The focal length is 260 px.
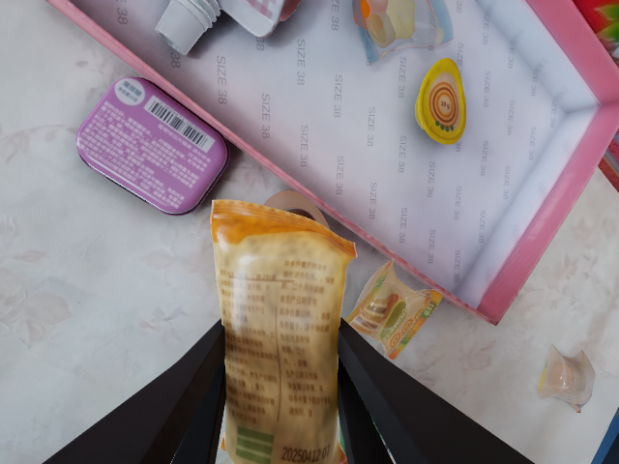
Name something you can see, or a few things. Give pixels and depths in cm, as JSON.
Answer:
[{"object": "yellow egg shaped snack", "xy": [436, 111], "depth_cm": 15.7}, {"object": "orange edged biscuit packet", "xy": [286, 251], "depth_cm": 8.7}, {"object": "purple mint tin", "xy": [184, 159], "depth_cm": 12.0}, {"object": "orange candy packet", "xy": [380, 314], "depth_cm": 15.1}]

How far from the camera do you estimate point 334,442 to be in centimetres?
9.5

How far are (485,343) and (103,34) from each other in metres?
0.284

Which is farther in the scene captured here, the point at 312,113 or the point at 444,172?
the point at 444,172

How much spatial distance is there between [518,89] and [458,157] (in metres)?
0.068

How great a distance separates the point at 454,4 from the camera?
172mm

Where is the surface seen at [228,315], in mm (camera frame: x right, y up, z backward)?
(-28, -29, -88)

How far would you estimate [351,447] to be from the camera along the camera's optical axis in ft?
0.259

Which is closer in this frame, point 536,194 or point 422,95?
point 422,95

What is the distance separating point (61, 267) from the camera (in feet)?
0.395

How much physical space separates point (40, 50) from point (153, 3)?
0.056 metres

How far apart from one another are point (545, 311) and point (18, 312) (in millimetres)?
340

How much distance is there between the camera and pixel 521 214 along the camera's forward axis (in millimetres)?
192

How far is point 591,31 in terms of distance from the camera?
0.162 metres

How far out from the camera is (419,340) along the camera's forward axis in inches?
7.49

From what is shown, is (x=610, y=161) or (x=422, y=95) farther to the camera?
(x=610, y=161)

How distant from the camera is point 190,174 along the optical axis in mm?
121

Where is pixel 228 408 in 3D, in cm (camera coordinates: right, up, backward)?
(-2.9, -6.2, -9.1)
